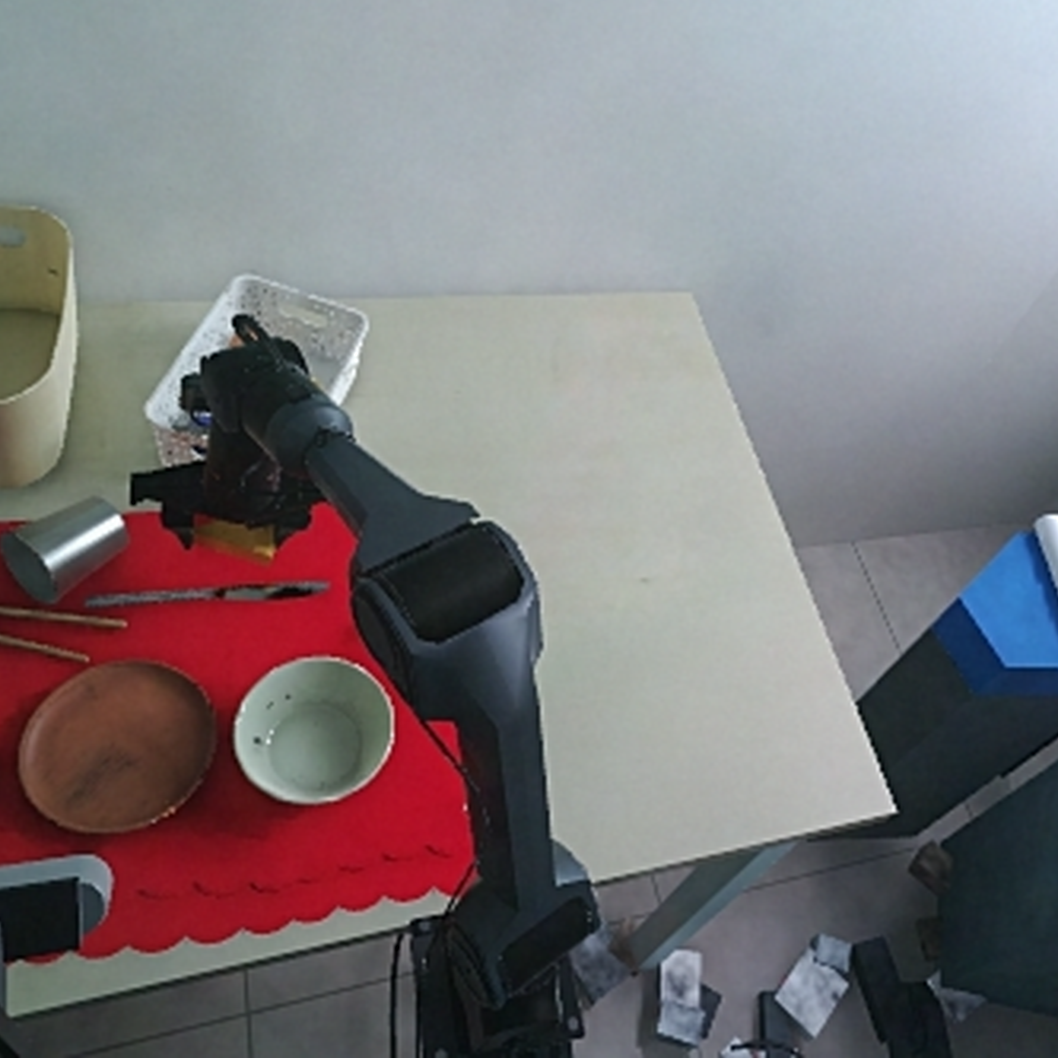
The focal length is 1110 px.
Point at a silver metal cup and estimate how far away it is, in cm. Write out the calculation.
Position in the image: (103, 535)
Edges: (15, 577), (110, 503)
Apparent size = √((110 - 15)² + (577 - 503)²) = 120 px
Physical size ≈ 10.6 cm
Depth = focal length × physical size / apparent size = 1110 × 10.6 / 120 = 98.0 cm
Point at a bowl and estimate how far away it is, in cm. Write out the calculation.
Position in the image: (281, 719)
Edges: (232, 730), (393, 730)
Apparent size = 393 - 232 = 161 px
Physical size ≈ 13.0 cm
Depth = focal length × physical size / apparent size = 1110 × 13.0 / 161 = 89.6 cm
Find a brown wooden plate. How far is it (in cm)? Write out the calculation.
Position in the image: (147, 729)
Edges: (115, 661), (115, 834)
Apparent size = 834 - 661 = 173 px
Physical size ≈ 14.7 cm
Depth = focal length × physical size / apparent size = 1110 × 14.7 / 173 = 94.3 cm
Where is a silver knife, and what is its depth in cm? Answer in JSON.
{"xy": [109, 598], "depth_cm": 99.7}
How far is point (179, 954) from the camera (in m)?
0.853
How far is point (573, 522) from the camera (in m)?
1.195
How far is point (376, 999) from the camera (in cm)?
153.1
